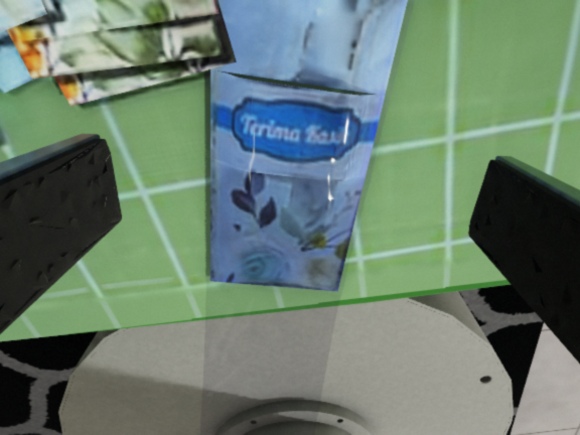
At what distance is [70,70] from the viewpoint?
0.11 metres

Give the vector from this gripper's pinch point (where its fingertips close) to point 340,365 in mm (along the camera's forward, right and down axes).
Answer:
(241, 47, 151)

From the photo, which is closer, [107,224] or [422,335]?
[107,224]

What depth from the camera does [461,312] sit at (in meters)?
0.33

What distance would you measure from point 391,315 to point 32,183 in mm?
287

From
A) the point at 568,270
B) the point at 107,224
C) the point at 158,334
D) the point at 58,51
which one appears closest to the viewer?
the point at 568,270

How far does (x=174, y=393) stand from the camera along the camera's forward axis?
352 millimetres

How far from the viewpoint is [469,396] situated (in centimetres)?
35.7

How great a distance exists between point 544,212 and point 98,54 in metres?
0.13

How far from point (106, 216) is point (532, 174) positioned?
0.10 metres

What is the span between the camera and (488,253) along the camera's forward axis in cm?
8.3

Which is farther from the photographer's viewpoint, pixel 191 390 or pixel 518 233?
pixel 191 390

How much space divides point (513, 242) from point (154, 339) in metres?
0.31

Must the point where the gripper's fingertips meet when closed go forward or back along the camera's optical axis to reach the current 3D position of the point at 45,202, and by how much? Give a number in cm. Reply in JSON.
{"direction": "back", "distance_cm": 2.3}

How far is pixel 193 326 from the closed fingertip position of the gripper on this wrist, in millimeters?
253

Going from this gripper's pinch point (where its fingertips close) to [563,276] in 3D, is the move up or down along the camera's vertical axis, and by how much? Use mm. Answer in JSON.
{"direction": "down", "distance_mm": 18}

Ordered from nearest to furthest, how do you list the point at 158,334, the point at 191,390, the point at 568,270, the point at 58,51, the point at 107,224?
the point at 568,270
the point at 107,224
the point at 58,51
the point at 158,334
the point at 191,390

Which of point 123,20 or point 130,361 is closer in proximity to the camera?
point 123,20

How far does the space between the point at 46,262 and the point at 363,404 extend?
0.37 meters

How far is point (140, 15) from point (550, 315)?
0.13 meters

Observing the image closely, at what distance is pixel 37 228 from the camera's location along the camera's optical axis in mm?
66

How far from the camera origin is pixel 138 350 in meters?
0.32

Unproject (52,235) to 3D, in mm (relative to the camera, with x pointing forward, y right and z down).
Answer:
(70, -46, 3)

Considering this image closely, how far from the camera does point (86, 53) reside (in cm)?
11.1

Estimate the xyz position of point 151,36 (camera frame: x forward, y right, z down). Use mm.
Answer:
(108, -42, -55)

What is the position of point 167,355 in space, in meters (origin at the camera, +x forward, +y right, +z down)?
(0.325, -0.111, 0.127)

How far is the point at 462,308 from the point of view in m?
0.34
